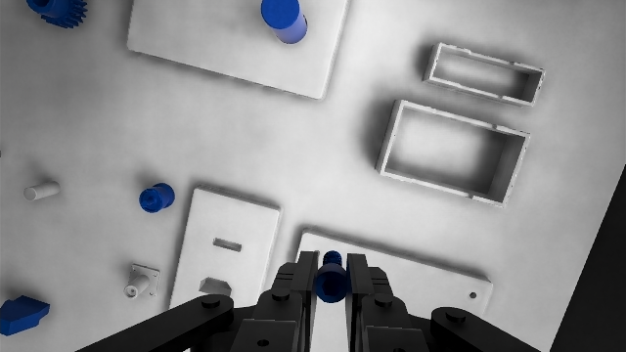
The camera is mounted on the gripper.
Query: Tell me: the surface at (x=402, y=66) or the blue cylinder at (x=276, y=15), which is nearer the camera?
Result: the blue cylinder at (x=276, y=15)
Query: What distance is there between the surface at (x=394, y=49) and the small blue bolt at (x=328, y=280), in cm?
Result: 12.8 cm
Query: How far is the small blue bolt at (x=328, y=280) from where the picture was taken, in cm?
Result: 15.0 cm
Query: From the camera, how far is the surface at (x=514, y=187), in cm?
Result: 21.7 cm
